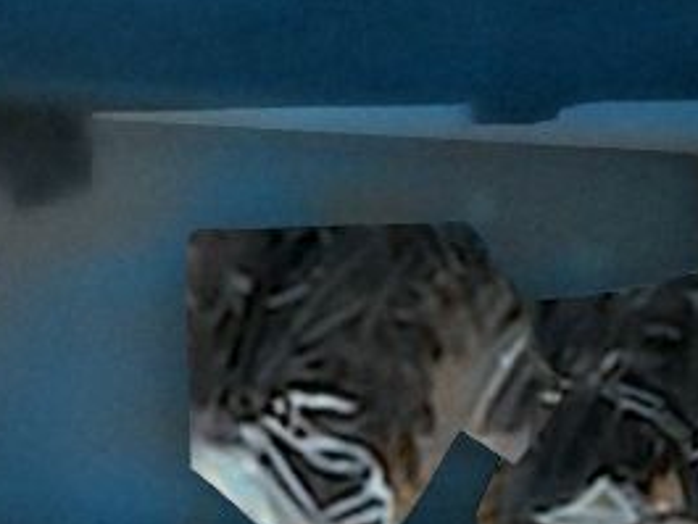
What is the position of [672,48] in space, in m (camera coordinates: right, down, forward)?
(0.051, -0.033, 0.126)

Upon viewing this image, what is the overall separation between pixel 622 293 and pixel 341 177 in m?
0.065

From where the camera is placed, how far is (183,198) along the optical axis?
0.548 feet

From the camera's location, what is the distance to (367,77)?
0.138 m

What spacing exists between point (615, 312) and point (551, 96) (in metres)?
0.049

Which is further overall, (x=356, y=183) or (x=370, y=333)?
(x=356, y=183)

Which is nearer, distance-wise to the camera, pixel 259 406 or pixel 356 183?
pixel 259 406

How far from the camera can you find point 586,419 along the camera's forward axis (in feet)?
0.574

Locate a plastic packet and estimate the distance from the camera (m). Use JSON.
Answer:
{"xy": [391, 375], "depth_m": 0.149}

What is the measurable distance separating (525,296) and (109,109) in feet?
0.324

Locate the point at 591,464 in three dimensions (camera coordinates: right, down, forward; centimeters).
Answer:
(5.3, 4.4, 17.3)

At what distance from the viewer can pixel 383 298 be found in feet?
0.482

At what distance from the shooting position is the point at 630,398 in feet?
0.562

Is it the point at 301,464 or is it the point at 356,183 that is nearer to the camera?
the point at 301,464

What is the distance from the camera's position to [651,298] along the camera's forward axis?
16.8 cm

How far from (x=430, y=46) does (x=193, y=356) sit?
7.2 cm

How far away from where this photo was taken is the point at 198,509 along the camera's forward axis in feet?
0.537

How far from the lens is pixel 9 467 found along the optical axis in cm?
15.5
